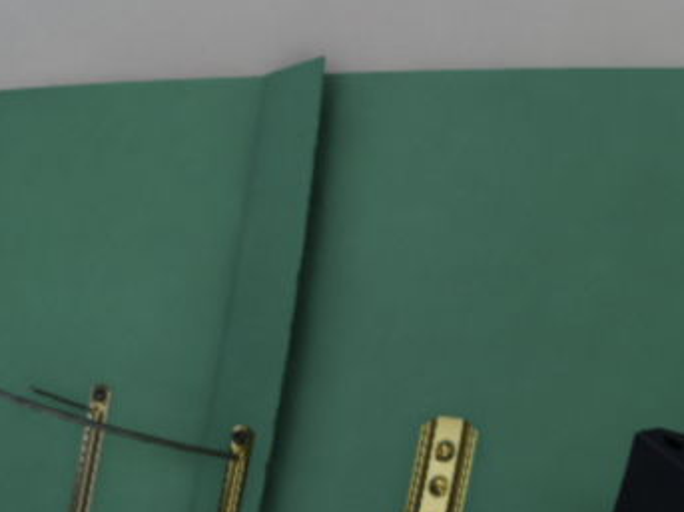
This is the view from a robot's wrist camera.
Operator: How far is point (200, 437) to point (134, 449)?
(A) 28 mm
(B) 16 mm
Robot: A
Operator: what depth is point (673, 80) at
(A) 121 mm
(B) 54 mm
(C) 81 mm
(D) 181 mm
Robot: D
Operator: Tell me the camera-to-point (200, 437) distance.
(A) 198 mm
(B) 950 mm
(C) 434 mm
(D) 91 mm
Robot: A
